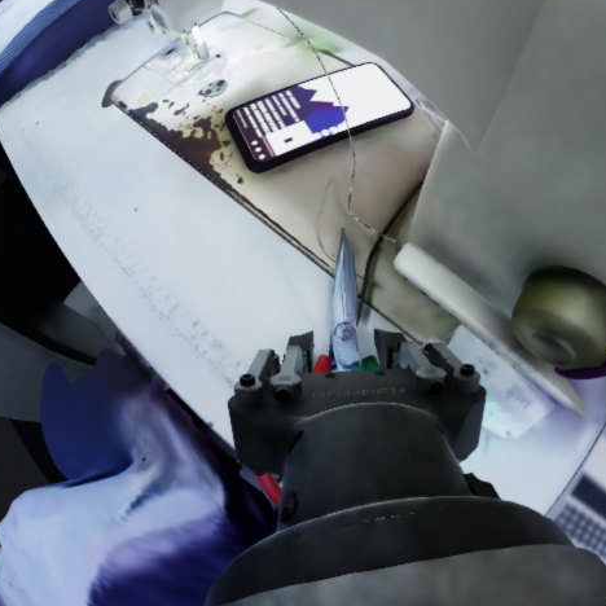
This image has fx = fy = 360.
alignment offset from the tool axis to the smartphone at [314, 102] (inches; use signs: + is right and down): -0.8, -7.1
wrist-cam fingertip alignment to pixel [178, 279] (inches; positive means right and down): -4.8, -1.3
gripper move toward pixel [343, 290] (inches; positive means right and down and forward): +0.0, -1.0, +0.5
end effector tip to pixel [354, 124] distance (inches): 6.8
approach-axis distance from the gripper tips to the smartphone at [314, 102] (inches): 3.3
